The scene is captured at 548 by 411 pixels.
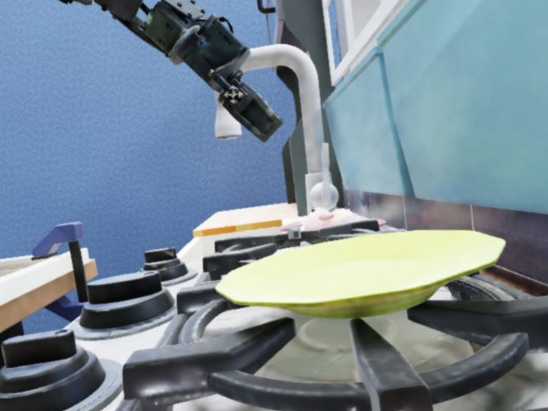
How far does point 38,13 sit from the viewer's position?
106.2 centimetres

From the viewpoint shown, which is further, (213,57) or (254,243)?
(213,57)

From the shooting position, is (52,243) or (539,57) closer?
(539,57)

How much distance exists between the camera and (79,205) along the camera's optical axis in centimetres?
110.1

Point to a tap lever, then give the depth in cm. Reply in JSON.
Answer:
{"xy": [327, 198], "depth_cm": 47.3}

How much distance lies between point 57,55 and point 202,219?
59.9 centimetres

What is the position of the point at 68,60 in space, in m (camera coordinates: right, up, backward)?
(-0.565, 0.398, -1.073)

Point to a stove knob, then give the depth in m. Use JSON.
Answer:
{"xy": [32, 372], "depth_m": 0.119}

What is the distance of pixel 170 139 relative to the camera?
109.8cm

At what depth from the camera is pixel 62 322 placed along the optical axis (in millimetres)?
1122

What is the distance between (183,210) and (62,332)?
1.001m

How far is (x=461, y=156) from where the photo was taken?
0.699 feet

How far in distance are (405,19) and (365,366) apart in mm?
220

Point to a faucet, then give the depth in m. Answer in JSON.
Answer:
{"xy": [286, 53], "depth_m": 0.505}

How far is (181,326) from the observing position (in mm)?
154

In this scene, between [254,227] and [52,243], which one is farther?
[254,227]

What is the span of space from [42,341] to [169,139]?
102.3 cm

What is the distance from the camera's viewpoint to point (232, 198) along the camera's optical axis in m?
1.116

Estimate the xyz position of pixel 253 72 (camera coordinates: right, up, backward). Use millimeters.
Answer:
(-58, 369, -1094)

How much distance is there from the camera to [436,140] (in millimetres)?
235

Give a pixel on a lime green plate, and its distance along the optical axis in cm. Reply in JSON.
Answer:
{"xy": [291, 277], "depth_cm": 15.5}
